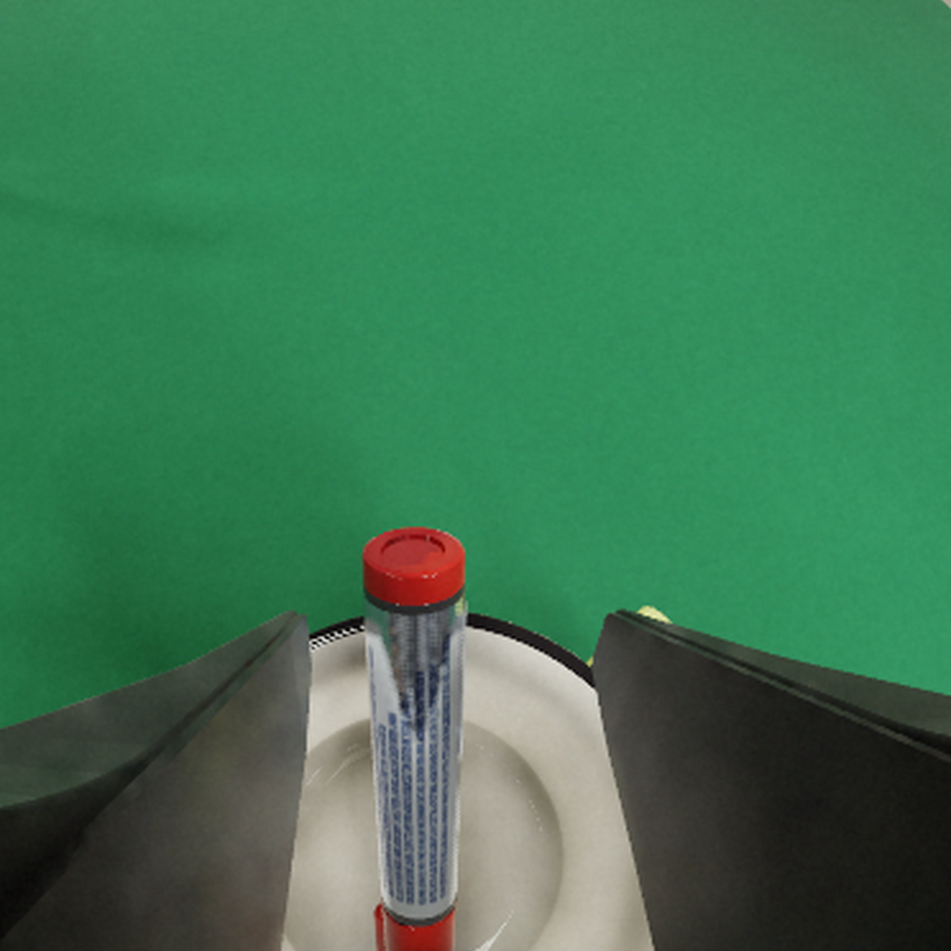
Operator: Hey, is the hand aimed at the spot at pixel (458, 420) to within about 1 inch? (yes/no)
Robot: No.
Operator: How much lateral travel brings the tool tip in line with the spot at pixel (811, 328) (inches)?
Robot: right: 6.3
Operator: Side offset from my fingertips to the spot at pixel (3, 282) (inches)?
Robot: left: 6.4
Operator: What distance is the marker at pixel (405, 622) from the camera at (inches)?
Robot: 5.1
